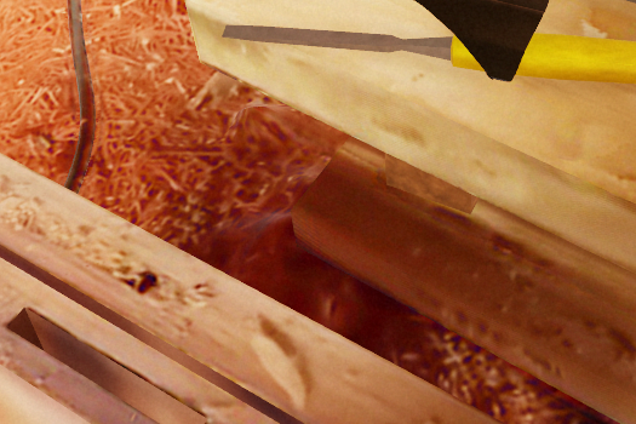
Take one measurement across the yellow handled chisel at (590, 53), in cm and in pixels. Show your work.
Real span ≈ 2.4 cm
Opposite edges: (587, 81), (592, 37)
Apparent span = sqrt((592 - 587)^2 + (81 - 37)^2) = 44 px
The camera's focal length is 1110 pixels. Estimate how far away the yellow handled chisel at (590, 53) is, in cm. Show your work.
Depth = focal length * real span / apparent span = 1110 * 2.4 / 44 = 60.5 cm
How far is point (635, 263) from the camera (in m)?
0.579
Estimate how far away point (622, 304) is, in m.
0.680
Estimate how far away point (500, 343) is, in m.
0.690
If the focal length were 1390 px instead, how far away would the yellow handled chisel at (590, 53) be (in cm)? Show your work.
Depth = focal length * real span / apparent span = 1390 * 2.4 / 44 = 75.8 cm
